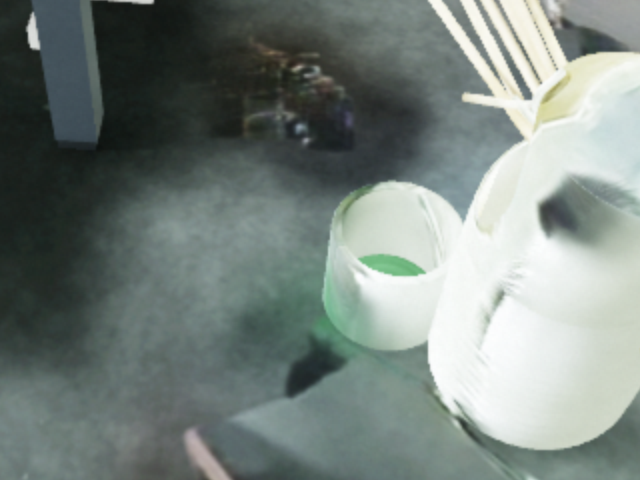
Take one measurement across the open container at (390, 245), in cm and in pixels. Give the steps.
Real span ~ 14.6 cm
Endpoints: (359, 343), (410, 184)
Span in the image = sqrt((410 - 359)**2 + (343 - 184)**2) = 167 px
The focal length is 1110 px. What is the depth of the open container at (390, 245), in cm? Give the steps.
Distance from the camera = focal length * real span / span in the image = 1110 * 14.6 / 167 = 97.0 cm
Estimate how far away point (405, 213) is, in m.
0.980
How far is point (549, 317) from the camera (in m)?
0.757
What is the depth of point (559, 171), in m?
0.682
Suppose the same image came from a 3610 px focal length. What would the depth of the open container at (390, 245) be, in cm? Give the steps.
Distance from the camera = focal length * real span / span in the image = 3610 * 14.6 / 167 = 315.6 cm
